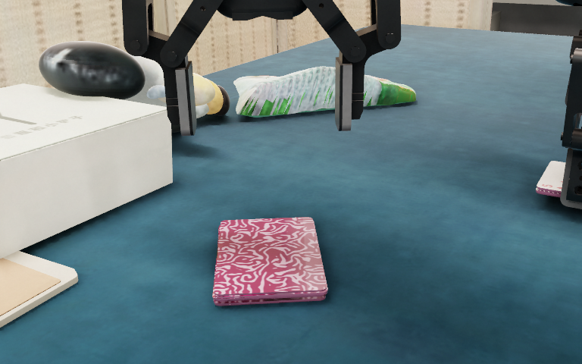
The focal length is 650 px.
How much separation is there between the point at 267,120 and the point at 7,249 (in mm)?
312

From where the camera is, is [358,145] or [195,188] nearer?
[195,188]

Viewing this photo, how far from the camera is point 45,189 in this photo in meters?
0.384

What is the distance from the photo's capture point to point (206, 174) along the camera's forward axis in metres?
0.501

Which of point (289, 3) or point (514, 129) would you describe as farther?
point (514, 129)

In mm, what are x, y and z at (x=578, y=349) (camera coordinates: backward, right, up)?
(-292, 129, -75)

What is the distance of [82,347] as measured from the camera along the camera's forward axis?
29.8cm

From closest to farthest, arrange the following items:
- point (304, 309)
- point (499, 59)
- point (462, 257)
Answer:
1. point (304, 309)
2. point (462, 257)
3. point (499, 59)

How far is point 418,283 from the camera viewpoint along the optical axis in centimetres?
34.6

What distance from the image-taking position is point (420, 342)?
0.979 feet

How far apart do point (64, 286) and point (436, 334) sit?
192 millimetres

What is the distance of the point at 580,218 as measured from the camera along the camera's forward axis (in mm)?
417

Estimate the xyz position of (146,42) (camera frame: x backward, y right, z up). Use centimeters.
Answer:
(-33.4, -7.4, 7.1)

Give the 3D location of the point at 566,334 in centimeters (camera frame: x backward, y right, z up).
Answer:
(-30.2, 12.7, -7.1)

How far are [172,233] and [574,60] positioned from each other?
0.831 feet

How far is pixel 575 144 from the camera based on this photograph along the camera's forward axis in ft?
1.234

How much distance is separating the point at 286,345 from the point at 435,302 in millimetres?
83

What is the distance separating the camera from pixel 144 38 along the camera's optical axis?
0.333 meters

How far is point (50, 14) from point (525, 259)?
0.618 m

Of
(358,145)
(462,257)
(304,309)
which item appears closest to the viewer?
(304,309)

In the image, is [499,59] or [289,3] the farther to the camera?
[499,59]

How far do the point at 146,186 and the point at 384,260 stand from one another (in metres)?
0.183

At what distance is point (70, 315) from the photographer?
32.3cm
